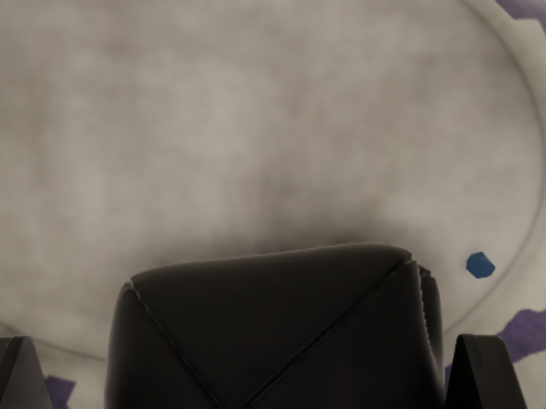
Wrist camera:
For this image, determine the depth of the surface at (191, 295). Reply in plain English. Roughly 11.3 centimeters from the viewpoint.
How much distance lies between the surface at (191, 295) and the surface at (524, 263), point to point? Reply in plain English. Just about 5.6 centimeters.
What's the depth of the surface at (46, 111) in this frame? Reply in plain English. 11.1 centimeters or so.
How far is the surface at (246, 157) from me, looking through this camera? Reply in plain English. It's roughly 11.5 centimeters from the lens.
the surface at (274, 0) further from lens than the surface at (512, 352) nope
